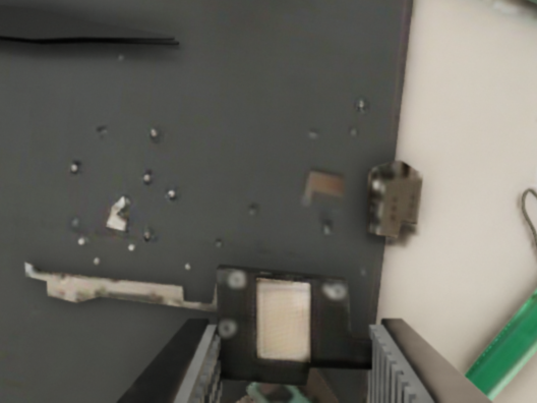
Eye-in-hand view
[request] Estimate the distance between the fingertips and the long metal bracket near <62, 285>. Use inches.
[reply] 3.1in
[request] L/R offset to the small metallic block near <383, 195> from the tips? Use inches.
[reply] right: 1.0in
[request] What would it take, sideways and vertically, for the arm to point at the black tweezers near <12, 31>? Use inches.
[reply] left: 3.1in; up: 3.3in
